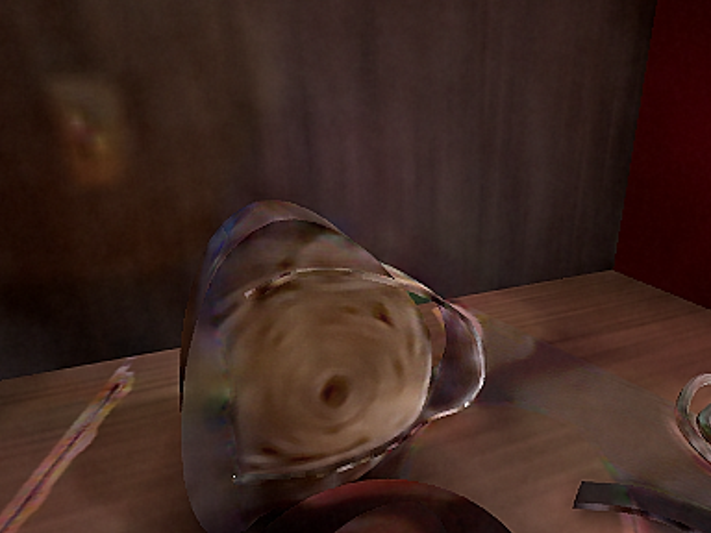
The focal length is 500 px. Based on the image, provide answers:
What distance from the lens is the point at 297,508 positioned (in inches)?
4.78

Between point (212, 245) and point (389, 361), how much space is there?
0.241 feet

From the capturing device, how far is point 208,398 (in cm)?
16.2

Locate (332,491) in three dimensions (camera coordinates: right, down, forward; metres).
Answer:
(-0.005, 0.059, 0.126)

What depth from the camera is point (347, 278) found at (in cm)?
16.6

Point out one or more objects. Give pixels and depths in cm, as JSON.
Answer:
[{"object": "dark strap", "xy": [660, 506], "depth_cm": 16.8}]

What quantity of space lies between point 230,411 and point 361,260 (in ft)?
0.216

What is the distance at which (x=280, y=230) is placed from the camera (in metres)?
0.154

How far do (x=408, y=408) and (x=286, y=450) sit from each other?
0.157 feet

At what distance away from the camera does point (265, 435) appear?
0.172 m

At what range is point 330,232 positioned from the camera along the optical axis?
0.159 m

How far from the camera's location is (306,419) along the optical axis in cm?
17.6

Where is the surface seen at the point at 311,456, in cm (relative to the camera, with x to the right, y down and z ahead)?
(-1.5, 7.1, 18.1)

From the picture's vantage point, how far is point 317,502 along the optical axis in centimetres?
12.2
